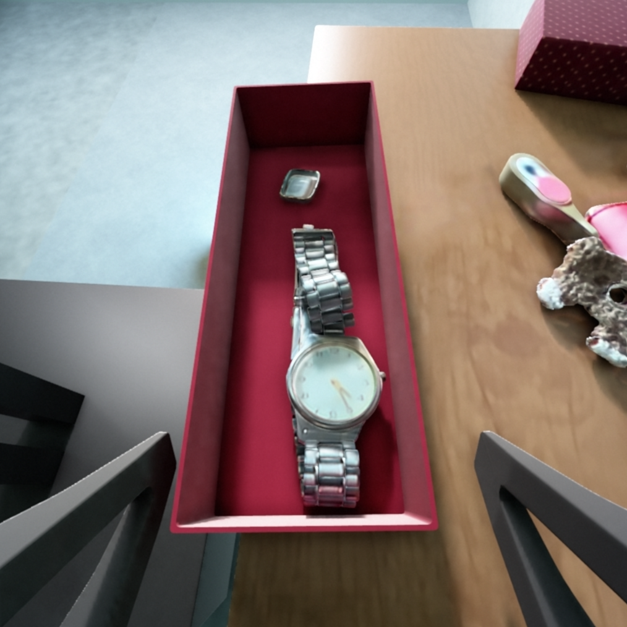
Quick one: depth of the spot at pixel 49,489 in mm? 560
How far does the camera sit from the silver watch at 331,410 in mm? 116
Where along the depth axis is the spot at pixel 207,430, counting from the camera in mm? 109
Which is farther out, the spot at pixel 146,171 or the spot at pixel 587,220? spot at pixel 146,171
